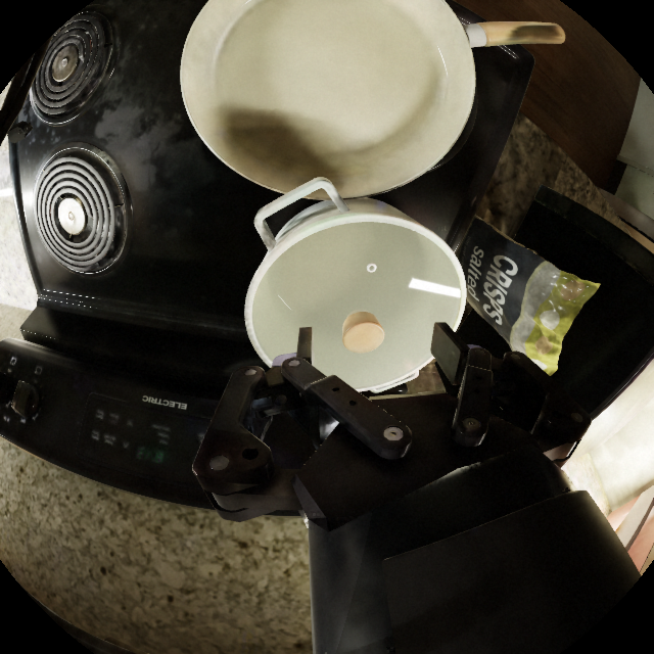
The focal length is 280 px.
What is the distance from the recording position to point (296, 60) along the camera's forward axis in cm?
19.1

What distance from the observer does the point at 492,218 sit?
40.4 centimetres

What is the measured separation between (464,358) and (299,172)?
261 mm

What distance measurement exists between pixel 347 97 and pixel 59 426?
0.54 m

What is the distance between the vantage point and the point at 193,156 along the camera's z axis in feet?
0.86

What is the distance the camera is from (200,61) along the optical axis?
16.5cm

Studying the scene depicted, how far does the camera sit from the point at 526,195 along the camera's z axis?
371mm

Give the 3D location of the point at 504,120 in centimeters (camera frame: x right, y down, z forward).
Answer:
(23.4, -27.3, 23.8)

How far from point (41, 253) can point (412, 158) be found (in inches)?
24.07

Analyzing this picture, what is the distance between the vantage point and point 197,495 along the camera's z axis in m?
0.26

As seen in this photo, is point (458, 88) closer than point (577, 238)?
Yes

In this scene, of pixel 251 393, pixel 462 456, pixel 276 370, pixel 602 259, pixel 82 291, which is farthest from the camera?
pixel 82 291

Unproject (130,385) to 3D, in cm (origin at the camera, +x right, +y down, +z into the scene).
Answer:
(-26.4, 7.9, 30.0)

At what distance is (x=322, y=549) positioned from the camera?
4.4cm

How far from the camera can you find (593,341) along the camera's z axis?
0.25 metres

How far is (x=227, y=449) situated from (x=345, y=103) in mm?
320

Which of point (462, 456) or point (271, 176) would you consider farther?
point (271, 176)
